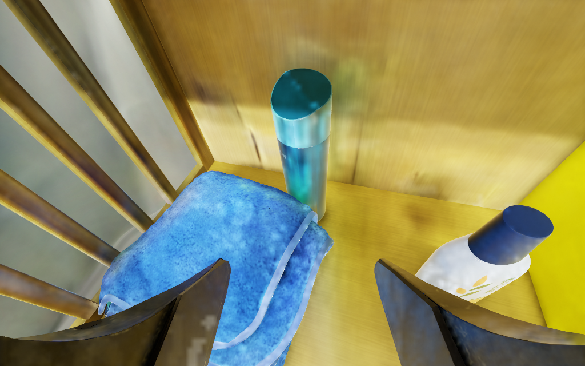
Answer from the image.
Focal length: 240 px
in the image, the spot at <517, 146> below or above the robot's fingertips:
above
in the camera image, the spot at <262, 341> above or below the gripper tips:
below
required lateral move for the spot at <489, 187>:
right
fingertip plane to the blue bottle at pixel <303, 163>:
11 cm
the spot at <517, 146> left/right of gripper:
right
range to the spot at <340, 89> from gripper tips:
19 cm
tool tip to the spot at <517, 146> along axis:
13 cm
